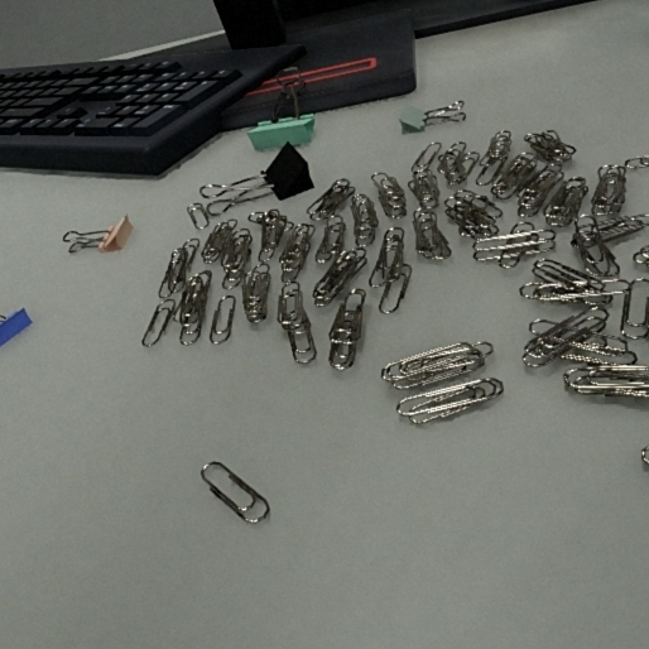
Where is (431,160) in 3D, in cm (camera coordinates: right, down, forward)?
(4.9, -7.5, 32.5)

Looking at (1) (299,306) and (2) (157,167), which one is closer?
(1) (299,306)

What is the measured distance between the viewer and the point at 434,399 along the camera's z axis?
0.687ft

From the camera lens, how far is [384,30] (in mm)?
460

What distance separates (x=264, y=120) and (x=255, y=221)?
0.122 metres

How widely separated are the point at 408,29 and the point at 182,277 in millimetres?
255

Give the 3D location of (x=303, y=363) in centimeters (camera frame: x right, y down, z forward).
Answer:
(-0.7, 1.2, 23.6)

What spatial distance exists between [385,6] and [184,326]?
1.214 ft

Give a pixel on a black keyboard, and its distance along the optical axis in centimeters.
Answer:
(62, 101), 48.2 centimeters

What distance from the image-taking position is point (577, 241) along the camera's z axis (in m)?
0.244

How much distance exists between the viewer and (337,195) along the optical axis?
1.019ft

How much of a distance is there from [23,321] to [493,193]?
203 millimetres

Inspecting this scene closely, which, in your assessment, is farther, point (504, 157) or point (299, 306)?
point (504, 157)

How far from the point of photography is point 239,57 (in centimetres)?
47.1

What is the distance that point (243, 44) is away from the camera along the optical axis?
1.625 ft

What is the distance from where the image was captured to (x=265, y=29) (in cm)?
48.6

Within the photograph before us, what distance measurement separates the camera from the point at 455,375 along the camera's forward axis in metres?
0.215

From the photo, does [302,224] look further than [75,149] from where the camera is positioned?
No
